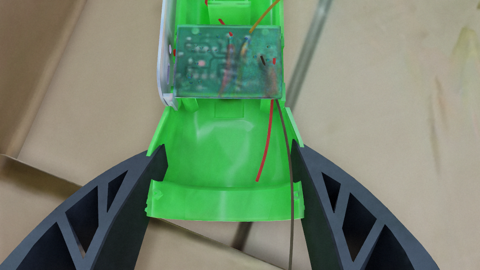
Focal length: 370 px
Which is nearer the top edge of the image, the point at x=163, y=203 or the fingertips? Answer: The fingertips.
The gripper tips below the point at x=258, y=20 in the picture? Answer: Yes.
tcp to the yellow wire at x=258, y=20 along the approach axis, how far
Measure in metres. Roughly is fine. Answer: 0.03 metres.
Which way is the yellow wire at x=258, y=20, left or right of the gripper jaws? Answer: Right.
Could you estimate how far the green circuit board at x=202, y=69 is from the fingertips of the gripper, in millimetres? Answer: 30 millimetres.
